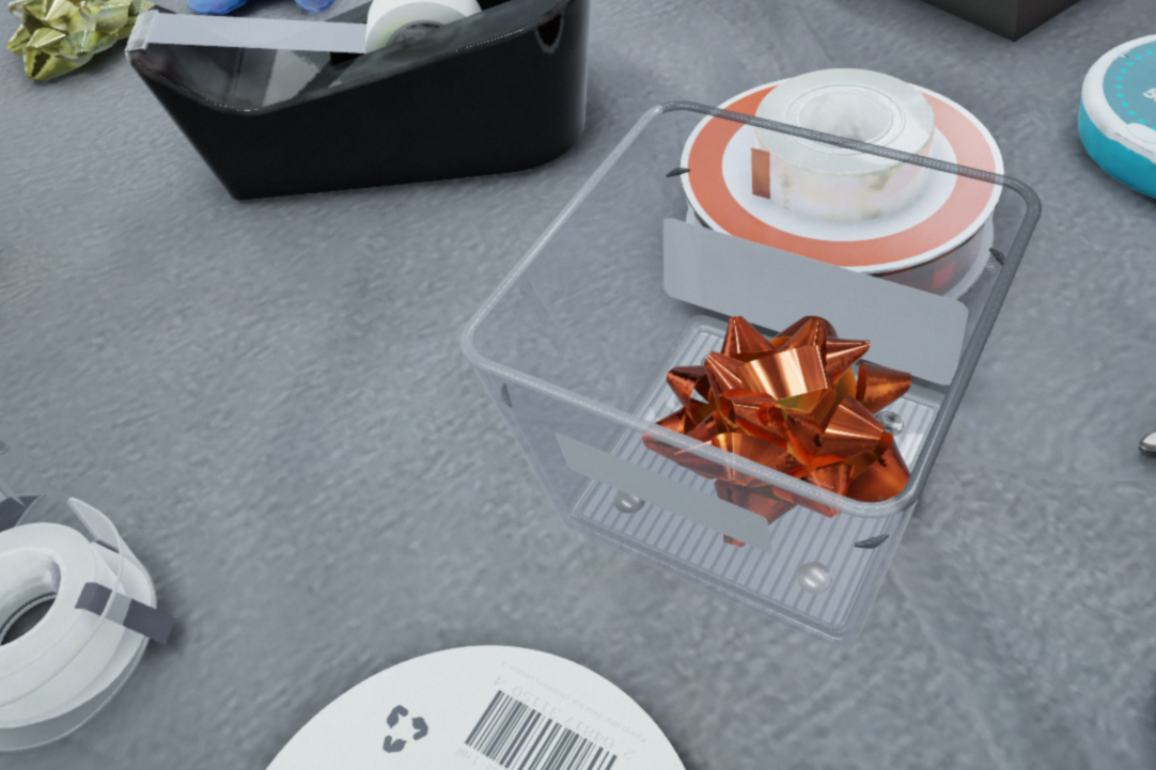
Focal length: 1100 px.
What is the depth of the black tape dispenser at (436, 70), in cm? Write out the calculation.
Real span ≈ 14.6 cm
Edges: (170, 118), (588, 43)
Span in pixels = √((588 - 170)² + (118 - 43)²) = 425 px
Depth = focal length · real span / span in pixels = 1100 · 14.6 / 425 = 37.8 cm
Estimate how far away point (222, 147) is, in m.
0.388
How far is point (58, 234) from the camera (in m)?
0.408
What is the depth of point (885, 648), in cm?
25.5
